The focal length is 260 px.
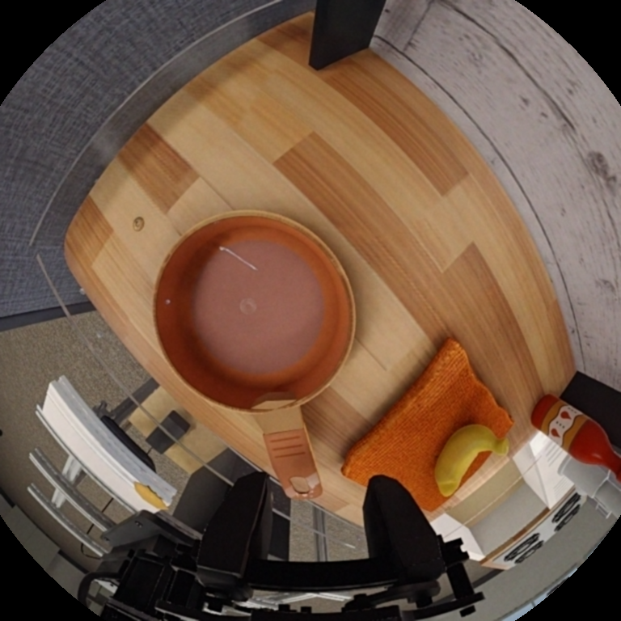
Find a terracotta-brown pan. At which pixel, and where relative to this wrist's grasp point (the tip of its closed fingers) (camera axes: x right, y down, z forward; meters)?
(268, 297), offset (-0.024, -0.083, 0.034)

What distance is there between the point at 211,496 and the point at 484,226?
563 millimetres

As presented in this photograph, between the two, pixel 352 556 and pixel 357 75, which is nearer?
pixel 357 75

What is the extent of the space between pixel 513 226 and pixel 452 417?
12.8 cm

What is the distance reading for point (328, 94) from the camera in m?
0.11

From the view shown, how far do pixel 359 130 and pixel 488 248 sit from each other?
0.10 m

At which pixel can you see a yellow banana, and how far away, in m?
(453, 457), 0.123 m

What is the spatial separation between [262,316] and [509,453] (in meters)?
0.24

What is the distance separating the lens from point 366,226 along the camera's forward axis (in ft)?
0.40

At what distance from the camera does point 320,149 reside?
11.4 centimetres

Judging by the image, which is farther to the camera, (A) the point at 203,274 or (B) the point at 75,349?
(B) the point at 75,349

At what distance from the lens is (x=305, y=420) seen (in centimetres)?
14.0

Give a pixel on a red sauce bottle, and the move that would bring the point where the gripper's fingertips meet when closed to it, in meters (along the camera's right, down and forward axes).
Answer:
(558, 422), offset (0.188, 0.010, 0.026)

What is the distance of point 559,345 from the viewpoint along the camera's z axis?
0.14 meters

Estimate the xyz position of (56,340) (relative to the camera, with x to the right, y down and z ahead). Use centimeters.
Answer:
(-101.2, 11.7, 65.6)

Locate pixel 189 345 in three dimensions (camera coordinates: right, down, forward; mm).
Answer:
(-64, 19, 124)

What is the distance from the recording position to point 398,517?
0.205 feet

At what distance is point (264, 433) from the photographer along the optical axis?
110 millimetres

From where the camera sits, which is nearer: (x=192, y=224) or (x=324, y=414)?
(x=192, y=224)

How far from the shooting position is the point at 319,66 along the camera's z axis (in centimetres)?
10.0
